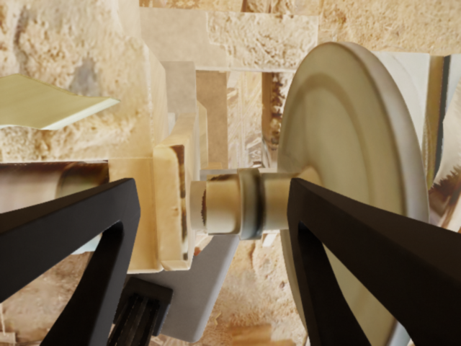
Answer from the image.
<question>I'd like the distance from the camera to the spot at pixel 382,125. Answer in inches.</question>
<answer>5.5</answer>
<question>Left or right of the claw is the spot at pixel 382,125?</question>
<answer>right</answer>
<question>alignment move for the spot at pixel 440,200, in inches? Positive means right and down.</question>
<answer>7.1, 3.3</answer>
<question>How far does the TCP still need to travel forward to reach the level of the spot at pixel 444,136, in inches?</question>
<answer>6.2</answer>
<question>State whether the spot at pixel 444,136 appears left or right of the gripper.</question>
<answer>right</answer>
